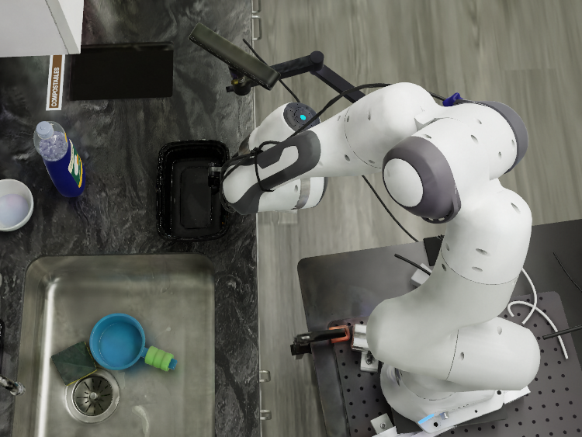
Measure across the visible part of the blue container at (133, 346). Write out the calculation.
Real size: about 9.9 cm
Edges: (133, 317), (133, 364)
Size in the image = 364 - 317 = 47 px
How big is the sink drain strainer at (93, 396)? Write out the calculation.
Real size: about 8.2 cm
Edges: (93, 376), (93, 415)
Size in the image = 415 - 376 = 39 px
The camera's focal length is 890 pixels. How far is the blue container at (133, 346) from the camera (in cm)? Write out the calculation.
Depth = focal length * real size / size in the image = 890 * 9.9 / 47 = 187.5 cm
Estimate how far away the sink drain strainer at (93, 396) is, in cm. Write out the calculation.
Depth = focal length * real size / size in the image = 890 * 8.2 / 39 = 187.1 cm
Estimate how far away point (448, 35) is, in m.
2.976
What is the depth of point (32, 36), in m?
1.476
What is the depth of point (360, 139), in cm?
128.2
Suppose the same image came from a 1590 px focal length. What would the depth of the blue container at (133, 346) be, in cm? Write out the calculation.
Depth = focal length * real size / size in the image = 1590 * 9.9 / 47 = 334.9 cm
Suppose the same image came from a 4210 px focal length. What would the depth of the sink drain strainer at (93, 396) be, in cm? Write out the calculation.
Depth = focal length * real size / size in the image = 4210 * 8.2 / 39 = 885.2 cm
